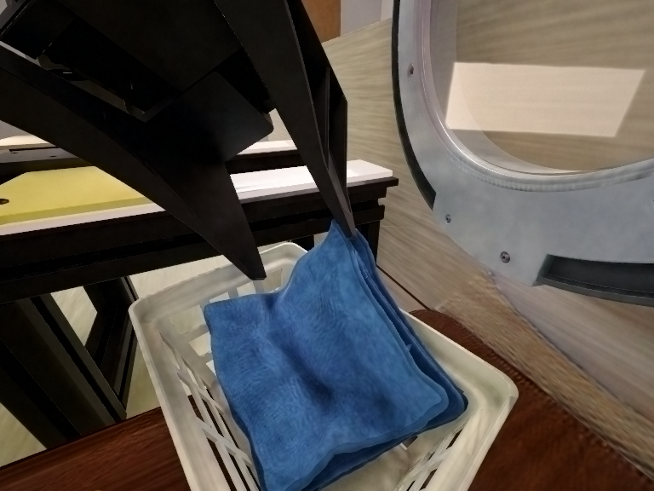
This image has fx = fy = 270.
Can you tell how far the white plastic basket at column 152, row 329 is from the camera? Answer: about 5.3 inches
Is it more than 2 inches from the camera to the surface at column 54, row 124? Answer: yes
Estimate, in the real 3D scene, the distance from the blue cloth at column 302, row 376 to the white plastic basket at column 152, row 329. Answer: about 3.1 inches
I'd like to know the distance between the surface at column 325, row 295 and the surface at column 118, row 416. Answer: about 10.8 inches
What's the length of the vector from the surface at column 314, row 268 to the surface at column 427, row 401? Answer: about 3.1 inches
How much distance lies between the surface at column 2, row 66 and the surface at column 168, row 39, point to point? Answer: about 1.8 inches
